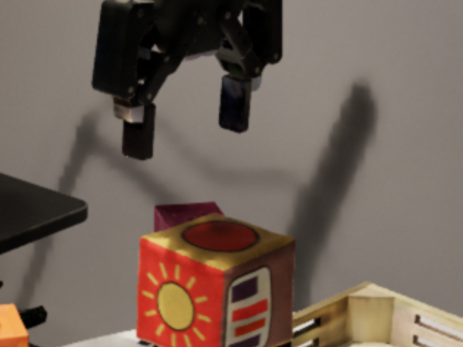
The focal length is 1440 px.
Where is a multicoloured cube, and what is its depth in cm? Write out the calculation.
Location: (207, 265)
Endpoints: (138, 290), (292, 295)
Span in pixels = sqrt((292 - 138)**2 + (295 - 290)**2) = 154 px
Actual span ~ 10.3 cm
Distance from the camera = focal length * actual span / span in pixels = 1440 * 10.3 / 154 = 96.3 cm
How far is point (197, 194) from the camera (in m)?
2.329
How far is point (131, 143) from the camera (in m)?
0.912
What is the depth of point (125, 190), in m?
2.439
